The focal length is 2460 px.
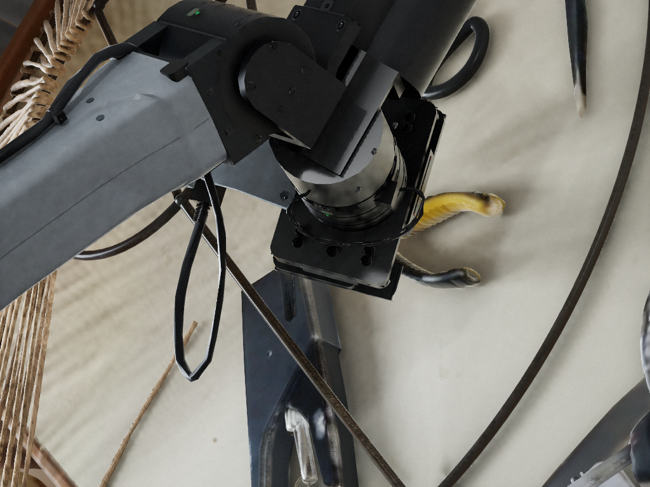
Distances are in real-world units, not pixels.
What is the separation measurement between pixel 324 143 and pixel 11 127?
0.498 metres

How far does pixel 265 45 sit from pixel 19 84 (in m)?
0.594

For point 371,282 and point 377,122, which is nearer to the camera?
point 377,122

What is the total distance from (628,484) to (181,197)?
1.103 feet

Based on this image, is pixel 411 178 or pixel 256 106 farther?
pixel 411 178

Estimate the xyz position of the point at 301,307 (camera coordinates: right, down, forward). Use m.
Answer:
(-0.014, 0.037, 1.417)

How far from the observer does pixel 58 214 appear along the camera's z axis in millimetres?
1112

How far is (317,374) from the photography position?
4.413 ft

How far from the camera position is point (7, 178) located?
1105 mm

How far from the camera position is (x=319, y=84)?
3.815 feet

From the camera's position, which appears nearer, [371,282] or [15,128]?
[371,282]

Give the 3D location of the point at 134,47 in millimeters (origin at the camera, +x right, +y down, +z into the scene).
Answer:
(-90, -93, 1164)

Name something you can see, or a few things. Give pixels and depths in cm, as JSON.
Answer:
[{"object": "thin light-brown strand", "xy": [162, 378], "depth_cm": 152.3}, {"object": "black tweezers", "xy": [578, 56], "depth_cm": 135.1}]

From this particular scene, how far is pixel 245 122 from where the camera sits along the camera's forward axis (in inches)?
45.30

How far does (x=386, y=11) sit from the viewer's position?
1.202 meters

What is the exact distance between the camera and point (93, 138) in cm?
111.6

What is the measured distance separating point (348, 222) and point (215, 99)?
16.0cm

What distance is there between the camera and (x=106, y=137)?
1.118 metres
